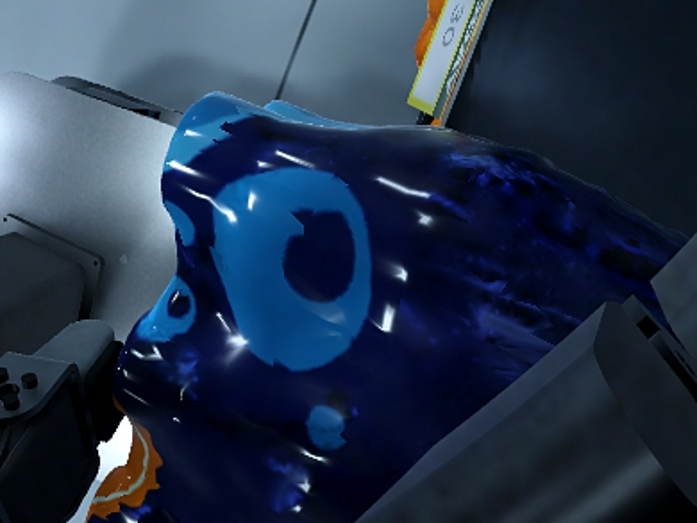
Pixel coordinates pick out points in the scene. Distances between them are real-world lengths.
The distance separating pixel x=58, y=400 and pixel x=168, y=488 is roughly 3.8cm.
The distance separating pixel x=390, y=434 and pixel x=176, y=316 is roughly 5.3cm.
The distance separating pixel x=508, y=38 and pixel x=403, y=318 is roughly 12.9cm.
Along the camera's viewing axis, pixel x=390, y=434 is 10.5cm out.
The distance from the camera to pixel x=329, y=241 is 10.0cm.
